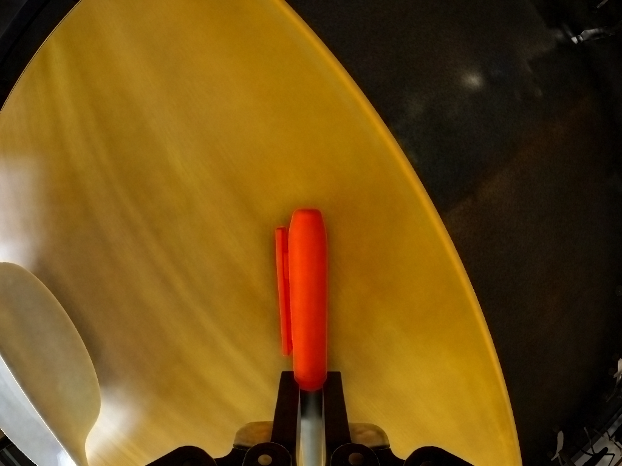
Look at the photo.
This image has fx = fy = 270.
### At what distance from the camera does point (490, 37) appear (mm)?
714 mm

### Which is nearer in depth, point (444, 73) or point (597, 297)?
point (444, 73)

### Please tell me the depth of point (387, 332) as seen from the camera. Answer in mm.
104 mm

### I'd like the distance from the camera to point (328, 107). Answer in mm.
89 mm

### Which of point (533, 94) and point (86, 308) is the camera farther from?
point (533, 94)

